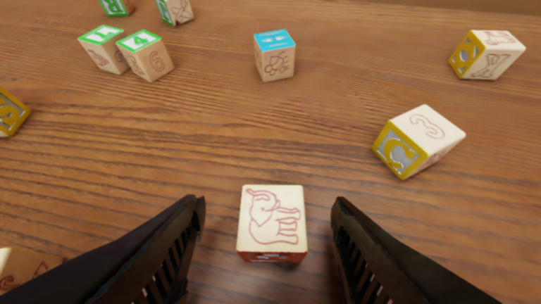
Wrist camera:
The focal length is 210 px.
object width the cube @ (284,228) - 1.1 in
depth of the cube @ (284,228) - 3.5 in
